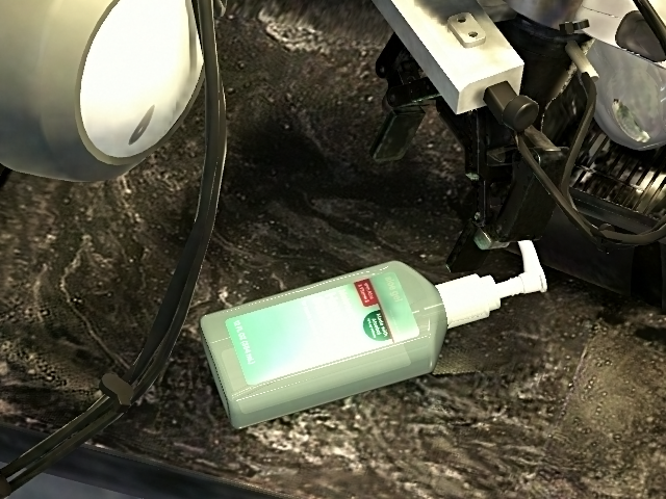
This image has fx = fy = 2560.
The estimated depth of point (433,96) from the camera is 1.43 m.
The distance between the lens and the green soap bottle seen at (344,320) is 1.52 m.
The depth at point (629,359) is 1.54 m.
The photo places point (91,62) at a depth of 0.88 m.
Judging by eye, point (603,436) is 1.51 m from the camera.
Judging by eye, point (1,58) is 0.87 m from the camera.
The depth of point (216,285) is 1.60 m.
